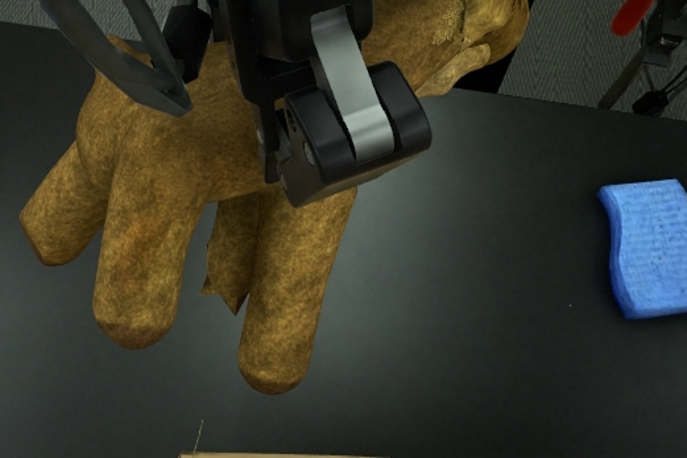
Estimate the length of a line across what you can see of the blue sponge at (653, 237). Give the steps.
True size ≈ 11.1 cm
Opposite edges: (644, 182), (666, 315)
Apparent size = √((666 − 644)² + (315 − 182)²) = 135 px
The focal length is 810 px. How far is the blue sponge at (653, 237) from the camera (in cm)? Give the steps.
Distance = focal length × true size / apparent size = 810 × 11.1 / 135 = 66.6 cm
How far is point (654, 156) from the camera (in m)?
0.710
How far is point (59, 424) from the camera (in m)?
0.628
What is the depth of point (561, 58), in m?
1.582
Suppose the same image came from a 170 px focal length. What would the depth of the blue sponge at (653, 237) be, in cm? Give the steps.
Distance = focal length × true size / apparent size = 170 × 11.1 / 135 = 14.0 cm
